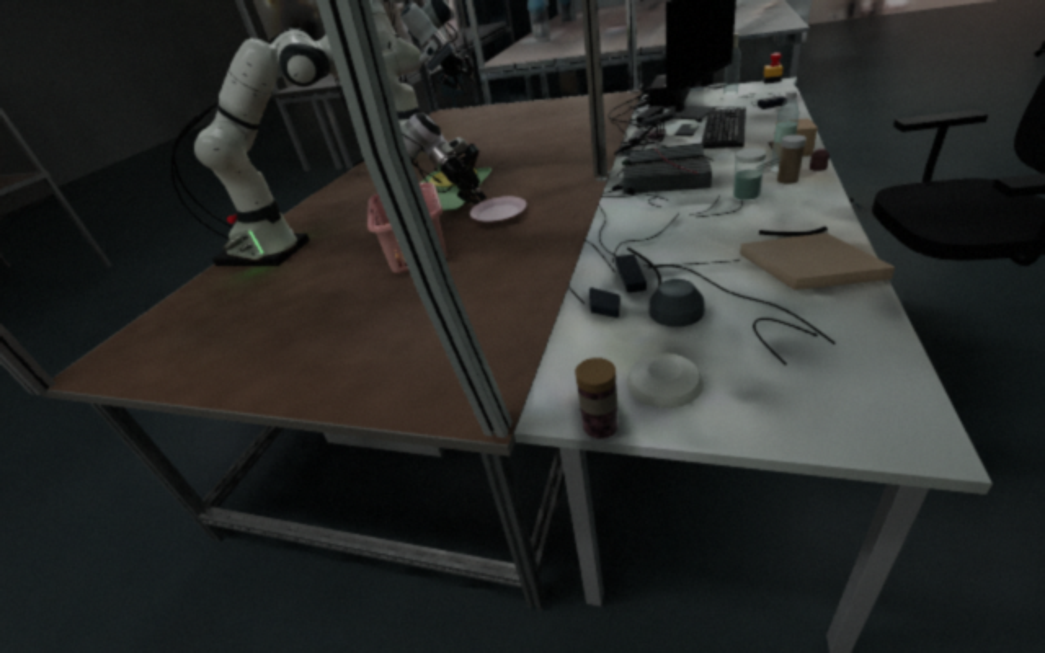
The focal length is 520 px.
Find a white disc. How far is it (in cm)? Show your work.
Pixel: (667, 382)
Edges: (627, 380), (703, 380)
Size in pixels = 703 − 627 = 76 px
Actual size ≈ 13.4 cm
Distance = focal length × actual size / size in pixels = 520 × 13.4 / 76 = 91.7 cm
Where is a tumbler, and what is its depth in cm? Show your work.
Pixel: (753, 178)
Edges: (747, 200), (750, 148)
Size in pixels = √((750 − 747)² + (200 − 148)²) = 52 px
Actual size ≈ 14.1 cm
Distance = focal length × actual size / size in pixels = 520 × 14.1 / 52 = 141.0 cm
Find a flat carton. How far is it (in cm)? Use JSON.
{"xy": [791, 258], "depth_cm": 116.8}
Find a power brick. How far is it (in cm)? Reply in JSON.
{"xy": [627, 275], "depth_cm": 123.2}
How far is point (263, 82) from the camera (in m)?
1.389
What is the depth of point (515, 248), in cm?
146.8
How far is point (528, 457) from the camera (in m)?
1.776
